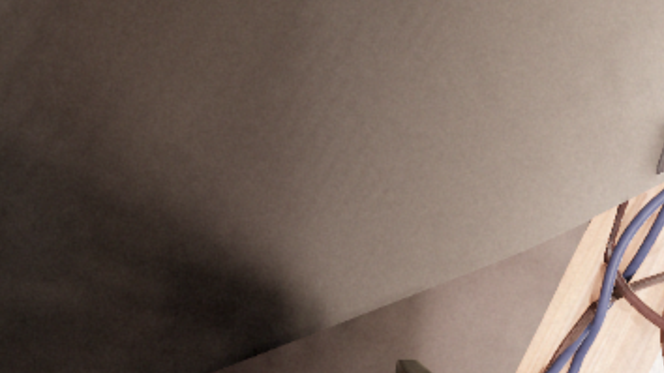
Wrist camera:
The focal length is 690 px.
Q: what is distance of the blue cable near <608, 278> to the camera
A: About 27.0 cm
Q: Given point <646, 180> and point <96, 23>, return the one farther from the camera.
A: Point <646, 180>
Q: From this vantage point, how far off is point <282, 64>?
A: About 8.1 cm
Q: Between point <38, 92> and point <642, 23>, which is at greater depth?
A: Point <642, 23>
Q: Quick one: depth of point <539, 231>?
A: About 15.1 cm
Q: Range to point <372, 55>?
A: About 9.3 cm
